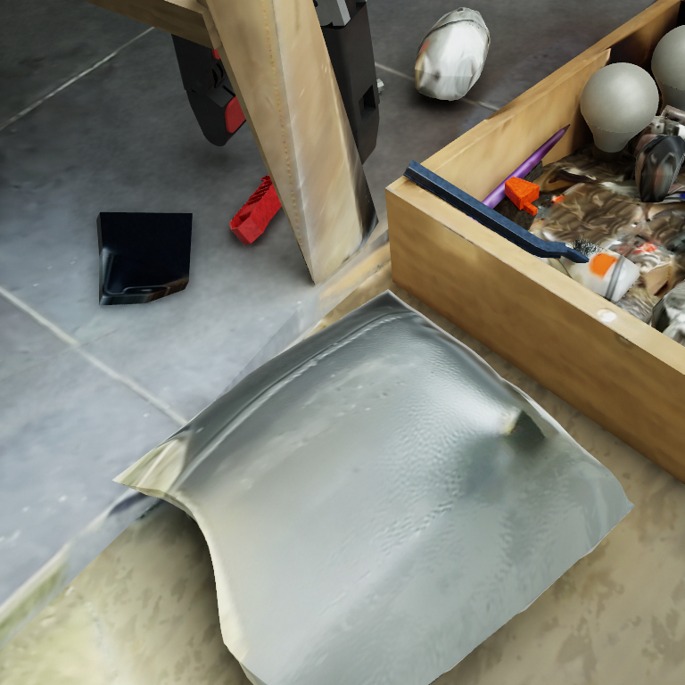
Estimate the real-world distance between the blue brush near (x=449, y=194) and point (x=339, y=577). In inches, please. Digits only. 11.8
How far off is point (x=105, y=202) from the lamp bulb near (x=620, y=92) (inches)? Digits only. 17.6
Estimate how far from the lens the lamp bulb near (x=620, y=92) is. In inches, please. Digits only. 29.9
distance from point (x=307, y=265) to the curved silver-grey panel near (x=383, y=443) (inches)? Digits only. 8.4
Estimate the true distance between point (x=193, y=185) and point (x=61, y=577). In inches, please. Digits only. 14.9
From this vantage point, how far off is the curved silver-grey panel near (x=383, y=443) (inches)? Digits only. 22.6
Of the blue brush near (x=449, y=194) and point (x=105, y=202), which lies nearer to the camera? blue brush near (x=449, y=194)
